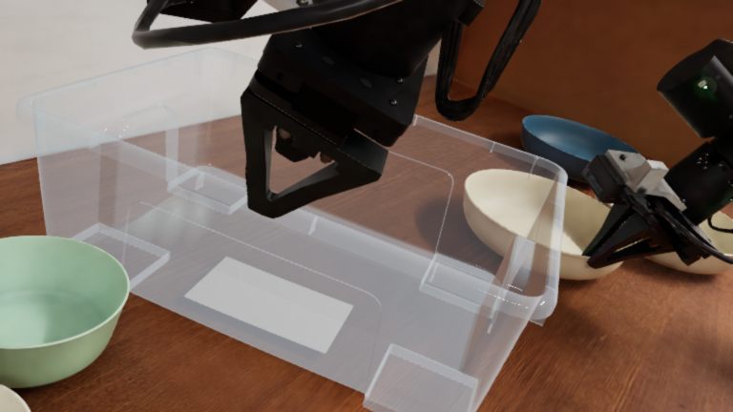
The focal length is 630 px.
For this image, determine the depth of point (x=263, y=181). about 11.9 inches
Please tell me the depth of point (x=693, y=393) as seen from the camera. about 21.9 inches
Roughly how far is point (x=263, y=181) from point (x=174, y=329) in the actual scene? about 8.5 inches
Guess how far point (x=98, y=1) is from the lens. about 24.5 inches
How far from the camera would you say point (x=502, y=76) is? about 51.7 inches
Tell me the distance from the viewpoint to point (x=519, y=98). about 51.5 inches
